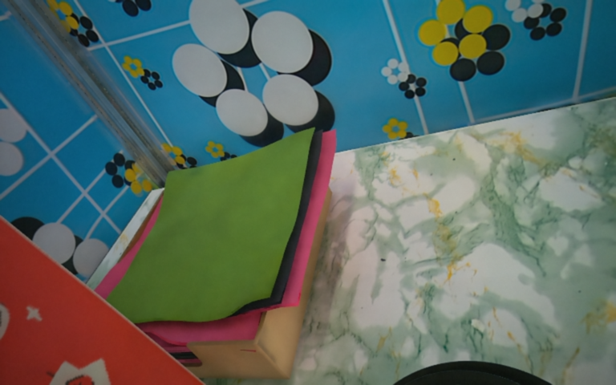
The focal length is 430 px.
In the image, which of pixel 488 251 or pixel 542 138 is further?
pixel 542 138

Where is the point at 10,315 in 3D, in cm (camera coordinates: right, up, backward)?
(-14.8, -6.1, -21.3)

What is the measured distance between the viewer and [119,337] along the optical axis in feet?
0.873

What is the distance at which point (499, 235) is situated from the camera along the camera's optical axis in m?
0.348

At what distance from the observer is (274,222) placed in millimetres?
370

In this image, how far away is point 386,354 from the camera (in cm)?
31.3

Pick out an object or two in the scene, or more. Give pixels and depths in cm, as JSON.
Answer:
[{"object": "green sheet", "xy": [220, 212], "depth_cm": 41.9}]

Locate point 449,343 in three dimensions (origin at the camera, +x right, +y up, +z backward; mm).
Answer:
(99, -106, -300)

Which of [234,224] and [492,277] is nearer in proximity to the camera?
[492,277]

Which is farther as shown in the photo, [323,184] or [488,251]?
[323,184]

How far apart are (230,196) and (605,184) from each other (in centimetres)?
32.8

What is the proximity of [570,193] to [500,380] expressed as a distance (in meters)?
0.271

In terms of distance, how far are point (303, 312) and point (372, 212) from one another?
12.4cm

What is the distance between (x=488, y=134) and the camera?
443 millimetres

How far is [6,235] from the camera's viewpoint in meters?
0.219

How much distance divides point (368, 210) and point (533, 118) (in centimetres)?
19.1

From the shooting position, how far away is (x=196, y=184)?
1.563 ft

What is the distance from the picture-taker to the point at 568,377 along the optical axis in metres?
0.255
